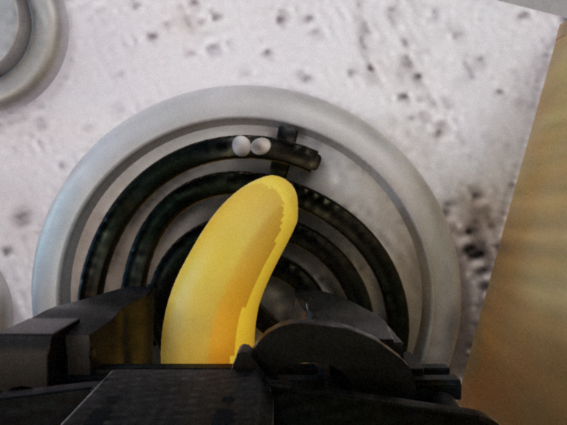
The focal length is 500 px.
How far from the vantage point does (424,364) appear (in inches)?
4.01

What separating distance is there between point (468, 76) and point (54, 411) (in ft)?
0.484

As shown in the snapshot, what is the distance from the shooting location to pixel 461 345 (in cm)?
16.7

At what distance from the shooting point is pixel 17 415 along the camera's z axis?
0.076m

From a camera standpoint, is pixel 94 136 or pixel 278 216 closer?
pixel 278 216

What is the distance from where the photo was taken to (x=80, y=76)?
16.1cm

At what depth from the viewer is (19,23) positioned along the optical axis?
14.9 cm

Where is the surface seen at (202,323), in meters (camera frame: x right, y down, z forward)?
(-0.020, 0.027, 0.121)

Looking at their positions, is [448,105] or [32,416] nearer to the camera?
[32,416]

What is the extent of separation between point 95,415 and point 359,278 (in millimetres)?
96

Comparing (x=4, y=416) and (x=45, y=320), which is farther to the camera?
(x=45, y=320)

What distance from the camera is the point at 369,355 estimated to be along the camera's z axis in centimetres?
8.4

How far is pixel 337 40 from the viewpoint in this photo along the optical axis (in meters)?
0.160

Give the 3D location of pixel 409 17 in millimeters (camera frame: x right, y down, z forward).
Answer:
(40, -63, 160)

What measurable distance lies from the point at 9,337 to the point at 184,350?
4.1cm

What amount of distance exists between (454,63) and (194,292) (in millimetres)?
110

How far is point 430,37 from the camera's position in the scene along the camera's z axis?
0.160 m

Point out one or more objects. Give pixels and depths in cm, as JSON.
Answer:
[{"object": "yellow banana", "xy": [230, 240], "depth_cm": 12.3}]
